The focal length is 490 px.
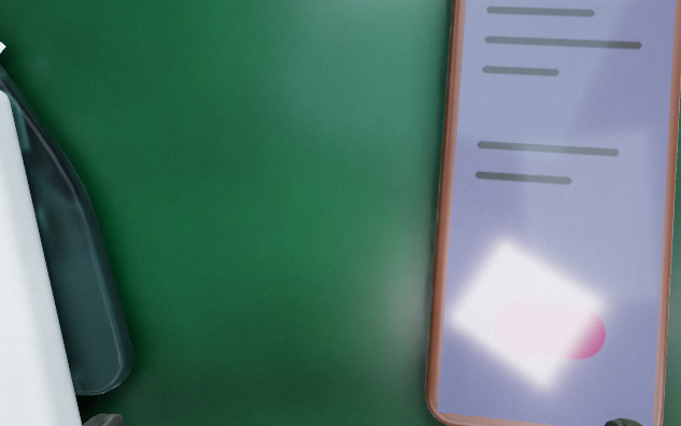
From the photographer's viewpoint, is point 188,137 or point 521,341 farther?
point 188,137

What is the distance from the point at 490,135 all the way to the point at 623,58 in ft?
0.160

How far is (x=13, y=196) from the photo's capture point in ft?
0.535

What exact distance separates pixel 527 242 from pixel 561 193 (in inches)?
0.76

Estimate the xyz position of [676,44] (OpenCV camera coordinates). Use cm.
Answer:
(10.8, -5.4, 15.8)

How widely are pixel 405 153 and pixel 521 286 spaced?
0.194 feet

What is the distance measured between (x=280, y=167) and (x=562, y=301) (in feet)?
0.344

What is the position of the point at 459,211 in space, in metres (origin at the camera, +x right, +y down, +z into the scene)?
(0.039, -0.001, 0.161)

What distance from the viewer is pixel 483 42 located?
0.163 meters

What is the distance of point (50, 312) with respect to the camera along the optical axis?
165mm

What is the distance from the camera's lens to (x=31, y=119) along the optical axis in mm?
178

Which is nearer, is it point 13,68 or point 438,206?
point 438,206

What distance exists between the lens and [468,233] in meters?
0.161

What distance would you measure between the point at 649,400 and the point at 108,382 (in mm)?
178

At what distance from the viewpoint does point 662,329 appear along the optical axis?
15.4 centimetres

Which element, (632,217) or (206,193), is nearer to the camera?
(632,217)

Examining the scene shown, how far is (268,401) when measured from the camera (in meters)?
0.174

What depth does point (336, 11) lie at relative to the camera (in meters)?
0.178

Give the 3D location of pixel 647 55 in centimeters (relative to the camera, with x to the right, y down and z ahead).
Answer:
(9.9, -5.1, 15.8)

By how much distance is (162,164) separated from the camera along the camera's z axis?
0.596 feet
